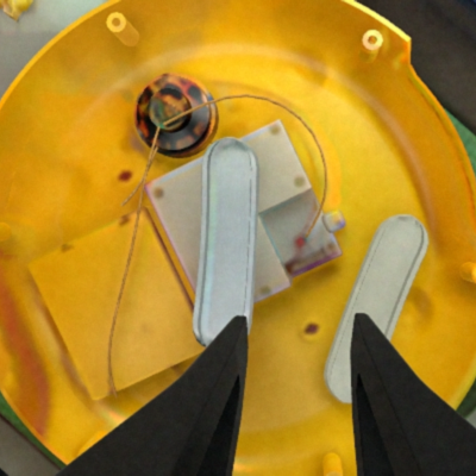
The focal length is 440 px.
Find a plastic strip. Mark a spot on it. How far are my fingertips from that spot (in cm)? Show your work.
Where the fingertips would meet: pixel (299, 333), depth ≈ 11.5 cm
Plastic strip: pixel (223, 246), depth ≈ 15.7 cm
Forward = object depth - fingertip depth = 15.7 - 11.5 = 4.2 cm
Right of the fingertips ≈ -2.7 cm
Down from the fingertips ≈ -2.2 cm
Straight-line distance = sqrt(forward^2 + right^2 + down^2) = sqrt(4.2^2 + (-2.7)^2 + (-2.2)^2) = 5.5 cm
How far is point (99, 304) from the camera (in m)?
0.165
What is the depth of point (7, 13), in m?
0.187
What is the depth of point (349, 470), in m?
0.162
